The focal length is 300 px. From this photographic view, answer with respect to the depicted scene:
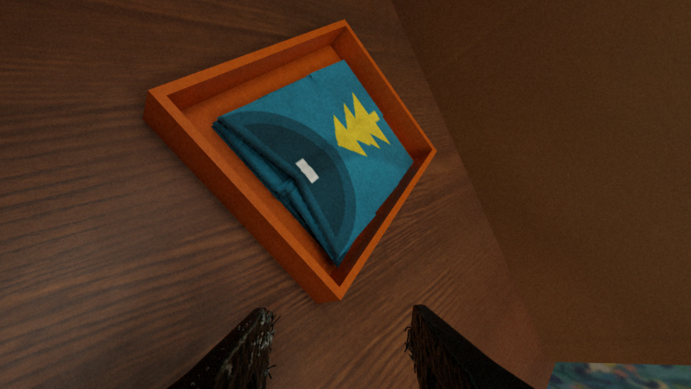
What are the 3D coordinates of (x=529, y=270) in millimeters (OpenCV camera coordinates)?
(329, 137, 521)

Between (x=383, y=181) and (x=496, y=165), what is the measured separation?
0.282 meters

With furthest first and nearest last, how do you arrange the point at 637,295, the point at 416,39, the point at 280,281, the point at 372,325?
the point at 416,39
the point at 637,295
the point at 372,325
the point at 280,281

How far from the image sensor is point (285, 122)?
304 millimetres

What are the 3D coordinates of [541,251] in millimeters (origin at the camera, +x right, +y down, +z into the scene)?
(337, 100, 504)

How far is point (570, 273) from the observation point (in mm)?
481

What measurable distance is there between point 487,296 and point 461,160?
9.77 inches

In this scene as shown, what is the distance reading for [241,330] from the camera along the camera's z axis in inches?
2.96

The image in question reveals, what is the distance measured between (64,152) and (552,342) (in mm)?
707

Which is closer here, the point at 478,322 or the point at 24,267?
the point at 24,267

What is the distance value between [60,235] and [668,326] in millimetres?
704

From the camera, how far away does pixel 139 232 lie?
0.706 ft

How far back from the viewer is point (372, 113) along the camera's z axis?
0.404 meters

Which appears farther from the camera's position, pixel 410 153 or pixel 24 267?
pixel 410 153

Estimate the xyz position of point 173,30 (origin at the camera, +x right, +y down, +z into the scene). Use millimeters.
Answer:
(-160, -151, 292)

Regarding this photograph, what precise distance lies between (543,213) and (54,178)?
60.1cm

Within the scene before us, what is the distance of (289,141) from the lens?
296 mm

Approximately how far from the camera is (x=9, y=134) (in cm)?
19.3

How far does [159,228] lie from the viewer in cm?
22.4

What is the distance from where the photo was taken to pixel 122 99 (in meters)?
0.242

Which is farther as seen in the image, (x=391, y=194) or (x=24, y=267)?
(x=391, y=194)

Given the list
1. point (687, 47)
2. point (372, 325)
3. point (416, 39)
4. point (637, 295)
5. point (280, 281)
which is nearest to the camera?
point (280, 281)

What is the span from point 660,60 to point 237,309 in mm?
568
